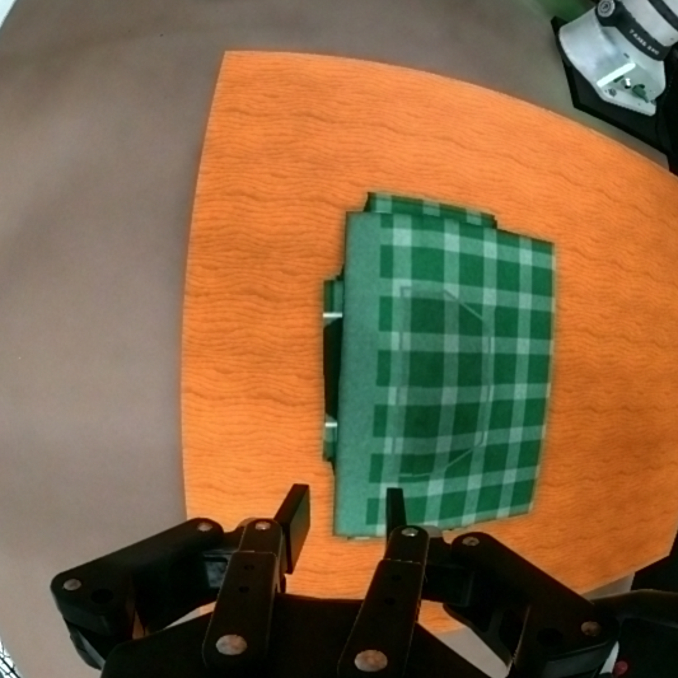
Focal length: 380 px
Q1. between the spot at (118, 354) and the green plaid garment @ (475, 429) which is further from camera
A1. The spot at (118, 354)

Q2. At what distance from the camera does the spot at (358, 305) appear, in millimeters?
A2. 282 millimeters

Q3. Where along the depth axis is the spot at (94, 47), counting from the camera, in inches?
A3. 13 inches

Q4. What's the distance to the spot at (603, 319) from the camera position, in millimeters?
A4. 332 millimeters

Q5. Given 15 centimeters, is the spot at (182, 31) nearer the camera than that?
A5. No

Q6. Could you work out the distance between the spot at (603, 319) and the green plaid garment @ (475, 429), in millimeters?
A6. 195 millimeters

